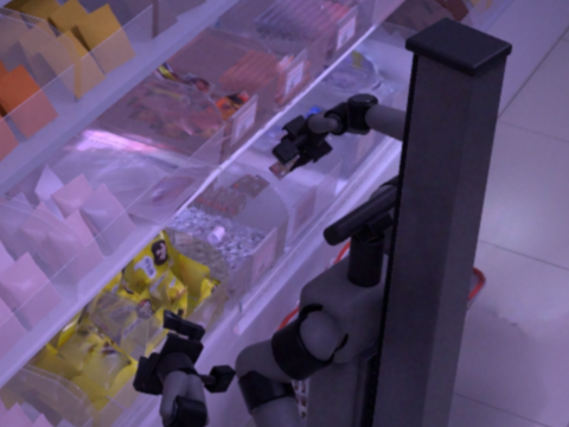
[INFO] Distance (the spot at pixel [377, 275], the clear plastic bin at [264, 206]): 0.61 m
[INFO] sensor-to-clear plastic bin at [264, 206] distance: 3.38 m
[INFO] distance camera to the spot at pixel [438, 161]: 2.56 m
[INFO] camera depth of the spot at pixel [377, 275]: 2.82 m
[INFO] the spot at pixel [373, 214] depth: 2.77 m
